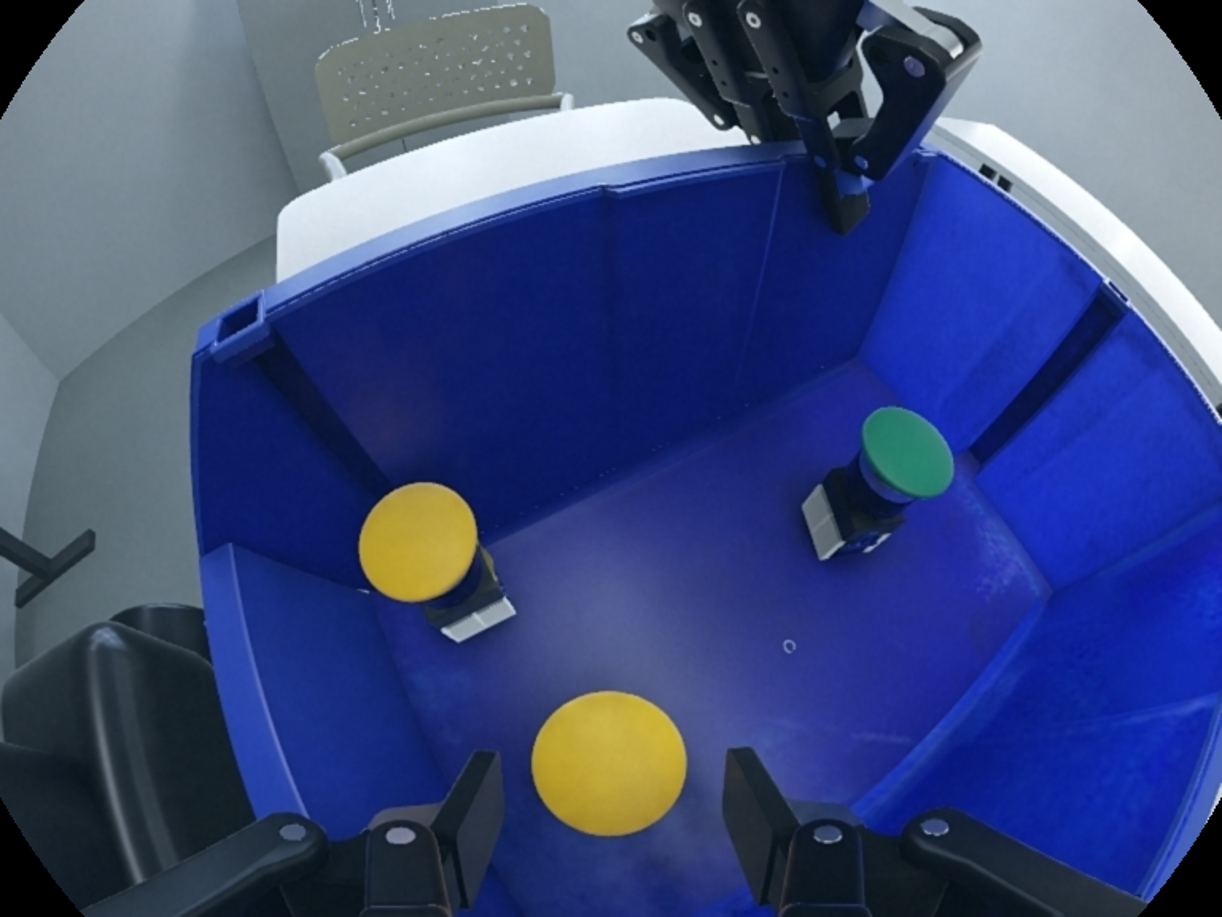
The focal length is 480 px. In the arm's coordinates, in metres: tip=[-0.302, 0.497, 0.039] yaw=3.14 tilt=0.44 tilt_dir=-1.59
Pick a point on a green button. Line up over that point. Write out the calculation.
Green button: at (887, 468)
Spot straight below the gripper: (612, 772)
Offset right in the picture ≈ 0.098 m
Offset up in the picture ≈ 0.090 m
Picture right, in the arm's axes = (cos(yaw), sin(yaw)) = (cos(3.14), sin(3.14)) = (-1.000, 0.002)
Picture up, in the arm's axes = (-sin(yaw), cos(yaw)) = (-0.002, -1.000)
Move = offset right · picture right + offset up · picture up = 0.098 · (-1.000, 0.002) + 0.090 · (-0.002, -1.000) = (-0.098, -0.090) m
Goal = tip + move = (-0.302, 0.497) + (-0.098, -0.090) = (-0.400, 0.407) m
Distance to move = √((-0.098)² + (-0.090)²) = 0.133 m
Already lined up (within 0.02 m)? 0.133 ≥ 0.02, so no
